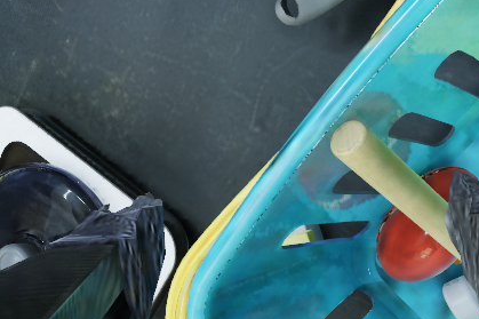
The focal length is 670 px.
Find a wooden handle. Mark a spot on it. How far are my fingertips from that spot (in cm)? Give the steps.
Where the fingertips would meet: at (302, 199), depth ~ 14.8 cm
Wooden handle: at (404, 193), depth ~ 25.0 cm
Forward = object depth - fingertip depth = 25.0 - 14.8 = 10.2 cm
Right of the fingertips ~ 4.5 cm
Down from the fingertips ~ -0.1 cm
Distance = sqrt(forward**2 + right**2 + down**2) = sqrt(10.2**2 + 4.5**2 + (-0.1)**2) = 11.1 cm
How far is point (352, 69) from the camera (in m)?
0.224
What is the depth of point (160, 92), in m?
0.406
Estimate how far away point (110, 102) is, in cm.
42.1
